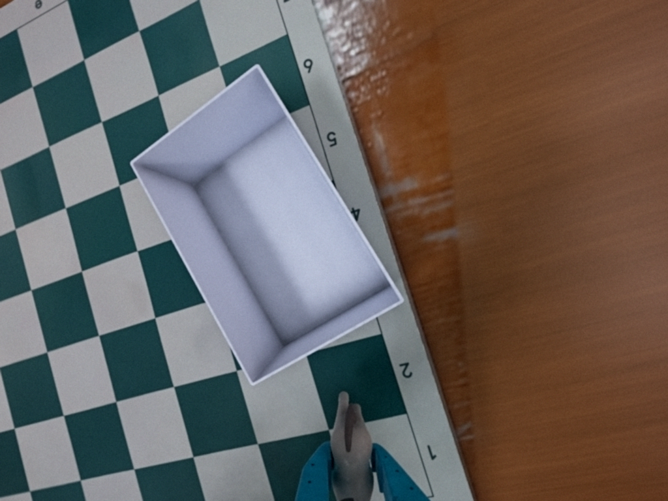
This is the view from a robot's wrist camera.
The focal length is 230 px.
- The white box near 282,310 to the grey toy horse near 355,473, how far? (Unit: cm) Format: JSON
- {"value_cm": 9.9}
- How far off is the white box near 282,310 from whoever took this picture? (Unit: cm) Format: JSON
- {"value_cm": 17.1}
- How much extra depth does the point at 391,273 have over the grey toy horse near 355,473? (Unit: cm) Format: JSON
- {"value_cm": 5.2}
- From this vantage point, how far off is the point at 507,122? (Unit: cm) Format: JSON
- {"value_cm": 15.3}
- Report the depth value at the point at 54,468. (Unit: cm) Format: JSON
- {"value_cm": 20.4}
- i need the depth for the point at 567,206
(Unit: cm) Format: JSON
- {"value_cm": 14.8}
- How far does the point at 222,381 lie from the point of view of this shot? (Unit: cm) Format: JSON
- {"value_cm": 18.0}
